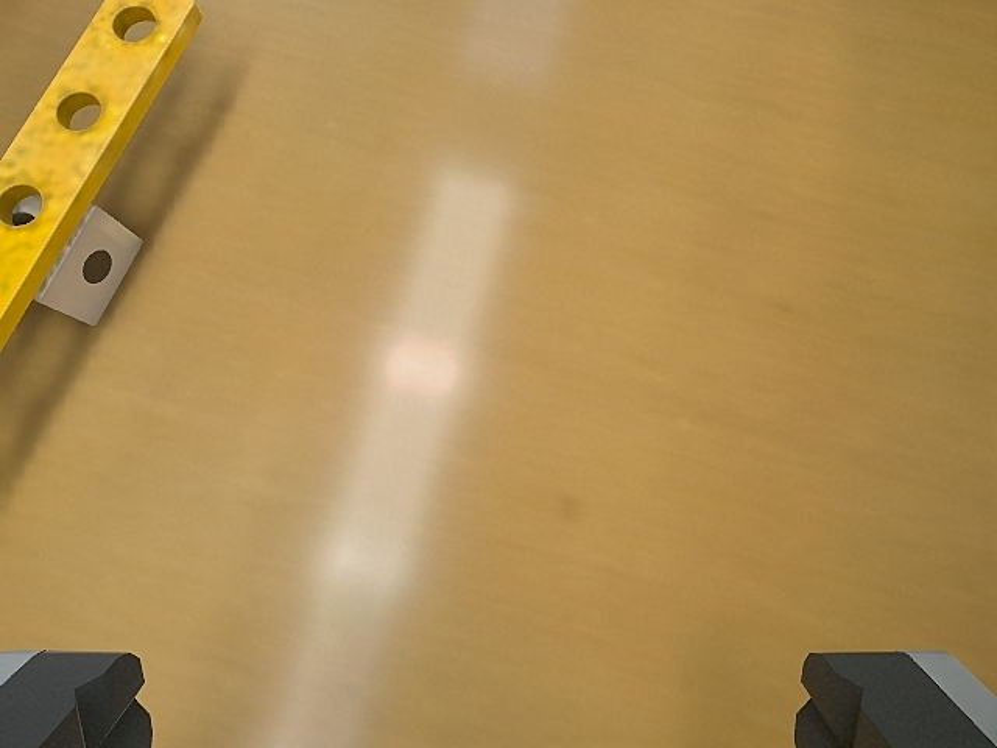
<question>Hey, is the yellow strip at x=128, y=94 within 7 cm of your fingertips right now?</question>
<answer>No.</answer>
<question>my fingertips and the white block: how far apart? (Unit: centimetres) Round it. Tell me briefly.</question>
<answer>The white block sits 16 cm from the gripper's fingertips.</answer>
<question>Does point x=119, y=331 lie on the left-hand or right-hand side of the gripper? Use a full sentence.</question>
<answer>To bring the tool in line with point x=119, y=331, nudge it left.</answer>
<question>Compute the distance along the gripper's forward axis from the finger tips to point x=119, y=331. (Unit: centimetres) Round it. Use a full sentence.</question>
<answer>The approach depth from the fingertips to point x=119, y=331 is about 12 cm.</answer>
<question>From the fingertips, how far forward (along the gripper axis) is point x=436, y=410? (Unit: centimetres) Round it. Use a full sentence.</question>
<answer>The approach-axis offset between the TCP and point x=436, y=410 is 11 cm.</answer>
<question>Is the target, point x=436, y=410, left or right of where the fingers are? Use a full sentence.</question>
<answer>With respect to the fingers, point x=436, y=410 is located on the left.</answer>
